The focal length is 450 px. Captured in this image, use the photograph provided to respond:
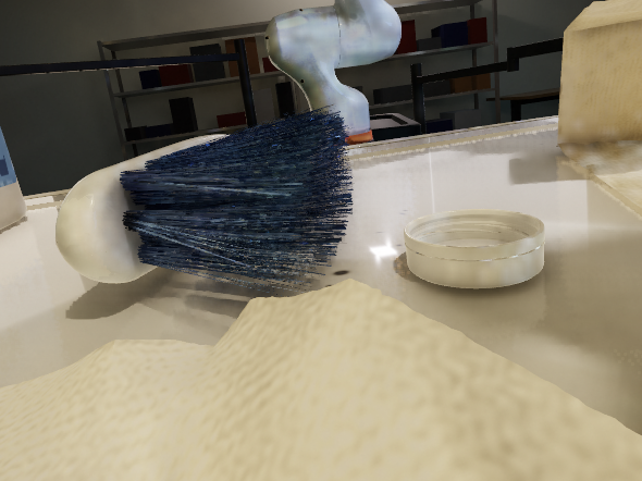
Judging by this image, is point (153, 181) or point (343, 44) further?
point (343, 44)

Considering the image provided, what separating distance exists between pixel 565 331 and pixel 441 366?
0.053 meters

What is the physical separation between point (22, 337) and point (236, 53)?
1.370 m

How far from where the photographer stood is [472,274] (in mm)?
104

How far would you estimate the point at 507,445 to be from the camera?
0.039 m

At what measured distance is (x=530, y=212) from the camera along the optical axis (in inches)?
6.25

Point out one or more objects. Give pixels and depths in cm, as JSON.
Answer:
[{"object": "white bottle cap", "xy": [435, 248], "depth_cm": 10.6}]

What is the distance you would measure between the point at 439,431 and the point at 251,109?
143.3 centimetres

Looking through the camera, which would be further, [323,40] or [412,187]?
[323,40]

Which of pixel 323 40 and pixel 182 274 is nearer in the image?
pixel 182 274

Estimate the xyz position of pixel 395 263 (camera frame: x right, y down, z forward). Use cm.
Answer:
(2.1, 0.6, 12.8)

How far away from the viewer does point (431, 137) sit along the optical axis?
392mm

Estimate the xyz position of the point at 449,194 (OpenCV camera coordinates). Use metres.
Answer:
(0.056, -0.021, 0.199)

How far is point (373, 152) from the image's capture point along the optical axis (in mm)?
349

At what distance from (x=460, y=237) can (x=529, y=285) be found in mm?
31

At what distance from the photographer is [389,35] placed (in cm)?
78.7

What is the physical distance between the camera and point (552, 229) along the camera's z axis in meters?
0.140

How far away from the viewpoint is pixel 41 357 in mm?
99
